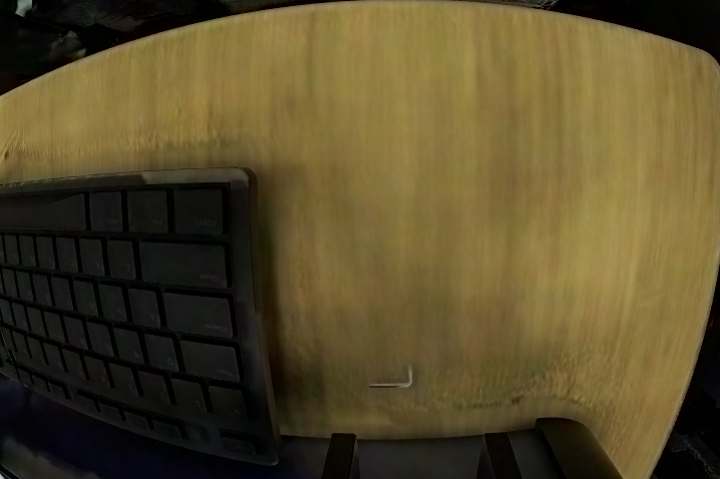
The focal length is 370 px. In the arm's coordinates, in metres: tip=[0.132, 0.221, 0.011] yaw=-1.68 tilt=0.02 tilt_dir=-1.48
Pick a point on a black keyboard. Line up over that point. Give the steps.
Black keyboard: pixel (117, 325)
Going straight down, the gripper lands at: (413, 359)
Offset right in the picture ≈ -0.127 m
Offset up in the picture ≈ 0.023 m
Picture right, in the arm's axes = (cos(yaw), sin(yaw)) = (cos(-1.68), sin(-1.68)) = (-0.109, -0.994)
Picture up, in the arm's axes = (-sin(yaw), cos(yaw)) = (0.994, -0.109)
Move = offset right × picture right + offset up × picture up = -0.127 × (-0.109, -0.994) + 0.023 × (0.994, -0.109) = (0.037, 0.124) m
New position = tip + move = (0.132, 0.221) + (0.037, 0.124) = (0.169, 0.345) m
Distance to move = √(0.037² + 0.124²) = 0.129 m
Lined up before moving (within 0.02 m)? 0.129 ≥ 0.02, so no
